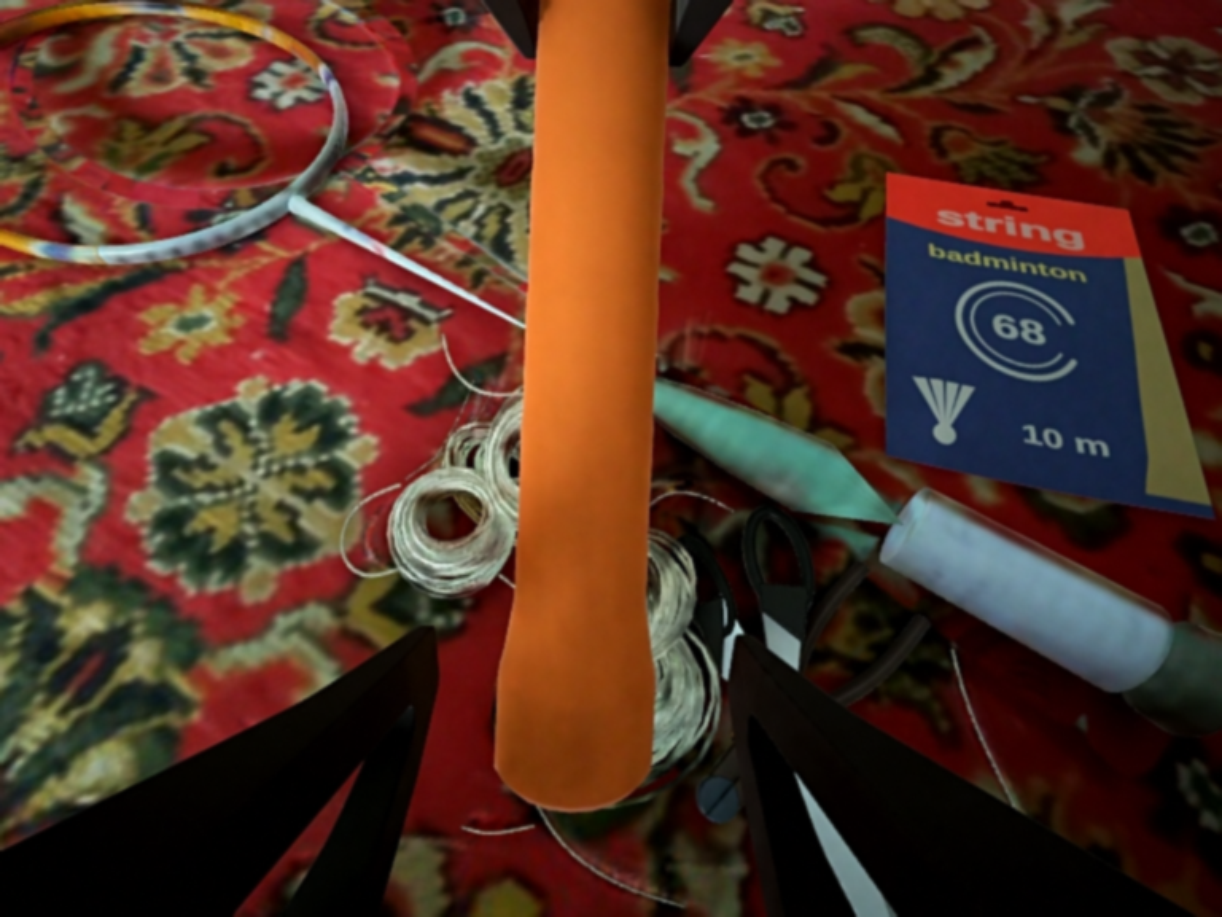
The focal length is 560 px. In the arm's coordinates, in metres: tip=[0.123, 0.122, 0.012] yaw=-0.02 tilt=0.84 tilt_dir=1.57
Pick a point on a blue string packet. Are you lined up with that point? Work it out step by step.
Blue string packet: pixel (1068, 366)
Spot straight below the gripper: (586, 659)
Gap right in the picture ≈ 0.208 m
Gap up in the picture ≈ 0.138 m
Picture right, in the arm's axes = (cos(yaw), sin(yaw)) = (cos(-0.02), sin(-0.02)) = (1.000, -0.020)
Picture up, in the arm's axes = (-sin(yaw), cos(yaw)) = (0.020, 1.000)
Move = gap right · picture right + gap up · picture up = 0.208 · (1.000, -0.020) + 0.138 · (0.020, 1.000) = (0.211, 0.134) m
Goal = tip + move = (0.123, 0.122) + (0.211, 0.134) = (0.334, 0.256) m
Distance to move = √(0.211² + 0.134²) = 0.250 m
Lined up (within 0.02 m)? 0.250 ≥ 0.02, so no
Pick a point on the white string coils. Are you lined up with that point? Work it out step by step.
White string coils: pixel (500, 540)
Spot straight below the gripper: (586, 659)
Gap right in the picture ≈ -0.032 m
Gap up in the picture ≈ 0.044 m
Picture right, in the arm's axes = (cos(yaw), sin(yaw)) = (cos(-0.02), sin(-0.02)) = (1.000, -0.020)
Picture up, in the arm's axes = (-sin(yaw), cos(yaw)) = (0.020, 1.000)
Move = gap right · picture right + gap up · picture up = -0.032 · (1.000, -0.020) + 0.044 · (0.020, 1.000) = (-0.031, 0.045) m
Goal = tip + move = (0.123, 0.122) + (-0.031, 0.045) = (0.092, 0.167) m
Distance to move = √((-0.031)² + 0.045²) = 0.055 m
Lined up (within 0.02 m)? 0.055 ≥ 0.02, so no
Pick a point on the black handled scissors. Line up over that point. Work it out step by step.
Black handled scissors: pixel (780, 628)
Spot straight below the gripper: (586, 659)
Gap right in the picture ≈ 0.065 m
Gap up in the picture ≈ 0.020 m
Picture right, in the arm's axes = (cos(yaw), sin(yaw)) = (cos(-0.02), sin(-0.02)) = (1.000, -0.020)
Picture up, in the arm's axes = (-sin(yaw), cos(yaw)) = (0.020, 1.000)
Move = gap right · picture right + gap up · picture up = 0.065 · (1.000, -0.020) + 0.020 · (0.020, 1.000) = (0.065, 0.019) m
Goal = tip + move = (0.123, 0.122) + (0.065, 0.019) = (0.188, 0.141) m
Distance to move = √(0.065² + 0.019²) = 0.068 m
Lined up to begin with (within 0.02 m)? 0.068 ≥ 0.02, so no
